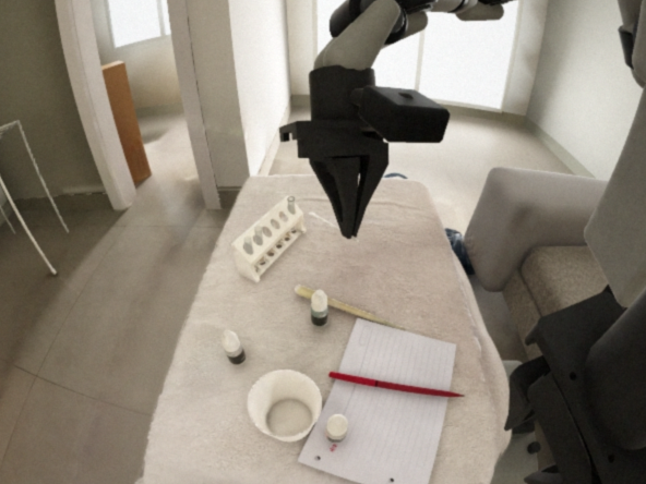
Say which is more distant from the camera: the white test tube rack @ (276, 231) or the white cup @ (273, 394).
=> white test tube rack
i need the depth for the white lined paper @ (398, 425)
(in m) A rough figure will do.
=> 0.30
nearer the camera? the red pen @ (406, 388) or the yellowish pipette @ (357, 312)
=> red pen
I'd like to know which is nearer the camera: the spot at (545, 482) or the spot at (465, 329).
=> spot at (545, 482)
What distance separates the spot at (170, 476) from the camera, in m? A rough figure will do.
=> 0.25
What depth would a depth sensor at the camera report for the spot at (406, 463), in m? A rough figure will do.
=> 0.26
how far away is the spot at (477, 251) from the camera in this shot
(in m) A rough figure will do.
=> 1.32
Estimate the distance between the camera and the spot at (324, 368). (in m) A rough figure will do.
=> 0.35
